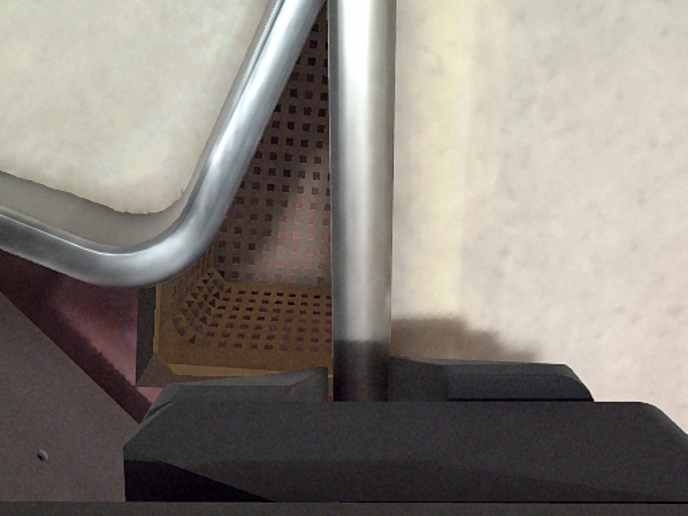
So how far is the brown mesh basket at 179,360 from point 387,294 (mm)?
About 340 mm
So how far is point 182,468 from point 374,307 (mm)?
About 74 mm
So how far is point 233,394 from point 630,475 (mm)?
About 49 mm
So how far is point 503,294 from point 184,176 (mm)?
About 130 mm
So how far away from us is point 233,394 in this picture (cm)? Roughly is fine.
About 8 cm
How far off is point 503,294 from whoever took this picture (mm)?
About 159 mm
